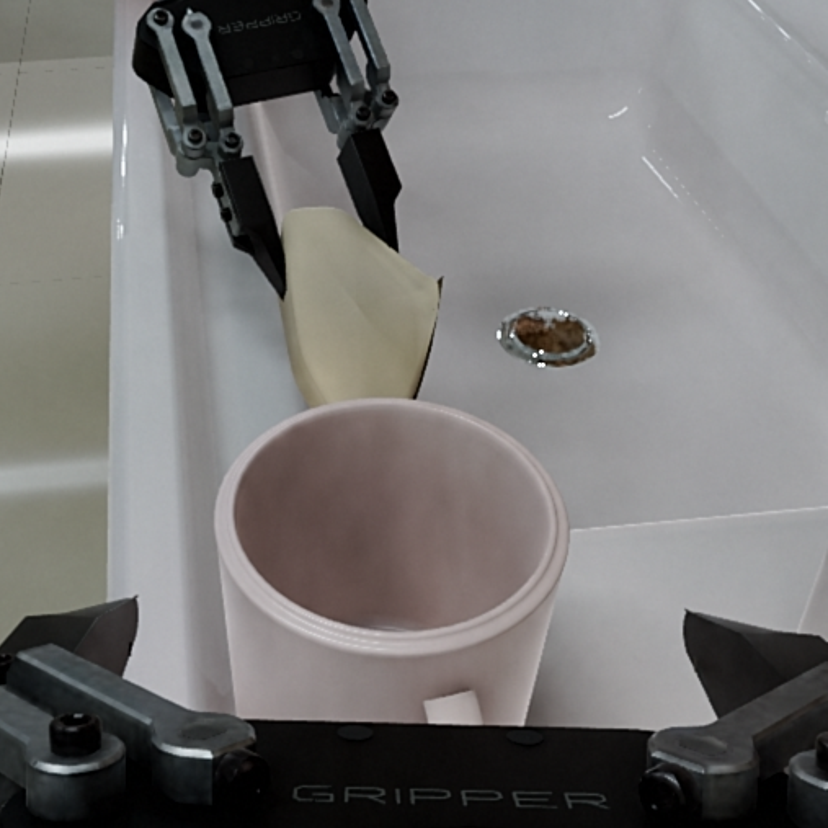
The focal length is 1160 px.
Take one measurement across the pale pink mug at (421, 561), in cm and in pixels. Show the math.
Physical span ≈ 7.8 cm
Edge pixels: (218, 556), (565, 565)
Span in pixels = √((565 − 218)² + (565 − 556)²) = 347 px
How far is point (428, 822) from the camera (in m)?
0.12
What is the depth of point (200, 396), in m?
0.43
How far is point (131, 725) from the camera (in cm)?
12.9
